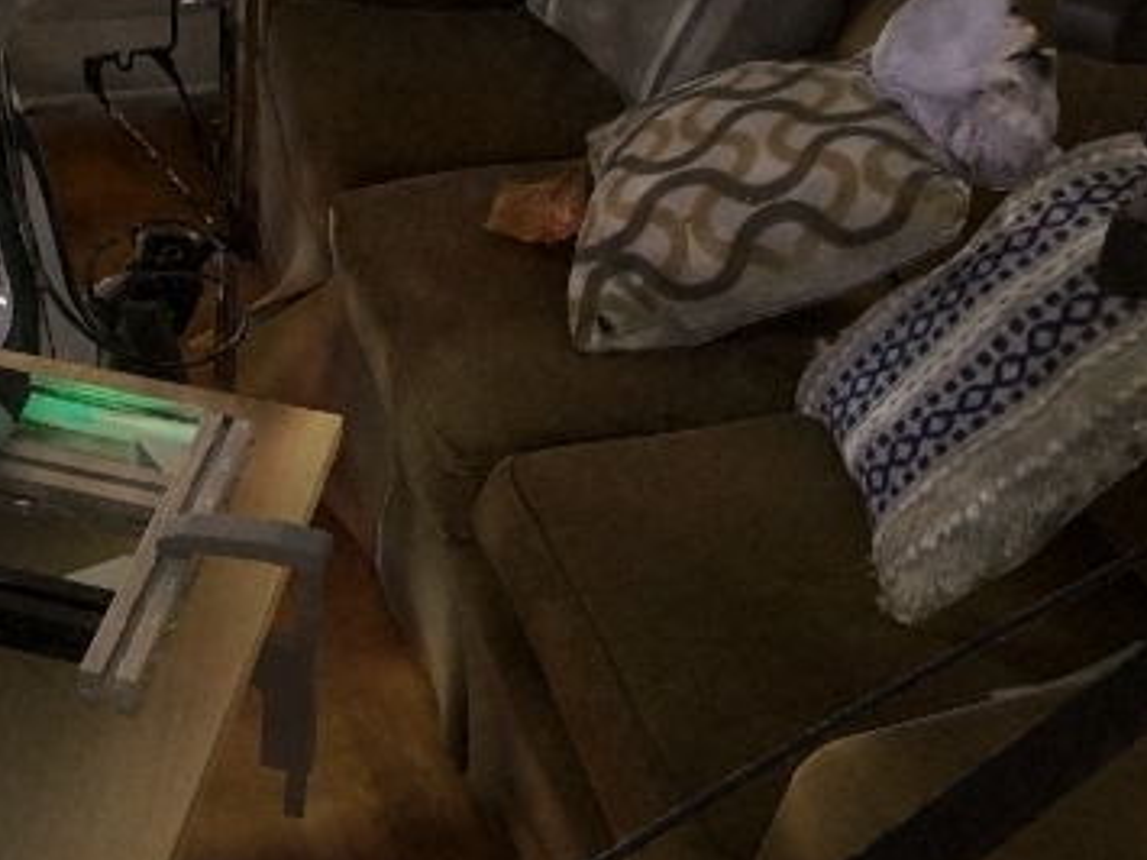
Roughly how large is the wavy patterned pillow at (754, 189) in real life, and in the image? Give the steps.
True size ≈ 39.5 cm
Opposite edges: (575, 252), (924, 130)
Size in pixels = sqrt((924 - 575)^2 + (252 - 130)^2) = 370 px
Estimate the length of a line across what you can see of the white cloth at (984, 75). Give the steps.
True size ≈ 15.8 cm
Opposite edges: (924, 132), (1034, 29)
Size in pixels = sqrt((1034 - 924)^2 + (132 - 29)^2) = 151 px
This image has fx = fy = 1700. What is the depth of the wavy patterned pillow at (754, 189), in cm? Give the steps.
Distance = focal length * true size / size in pixels = 1700 * 39.5 / 370 = 181.5 cm
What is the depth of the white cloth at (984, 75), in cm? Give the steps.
Distance = focal length * true size / size in pixels = 1700 * 15.8 / 151 = 177.9 cm
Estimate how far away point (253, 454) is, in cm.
127.7
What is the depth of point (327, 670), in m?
2.197
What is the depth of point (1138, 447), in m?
1.534
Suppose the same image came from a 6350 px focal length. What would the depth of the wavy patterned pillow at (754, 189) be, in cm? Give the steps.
Distance = focal length * true size / size in pixels = 6350 * 39.5 / 370 = 677.9 cm
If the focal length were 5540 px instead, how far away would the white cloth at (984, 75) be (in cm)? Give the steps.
Distance = focal length * true size / size in pixels = 5540 * 15.8 / 151 = 579.7 cm
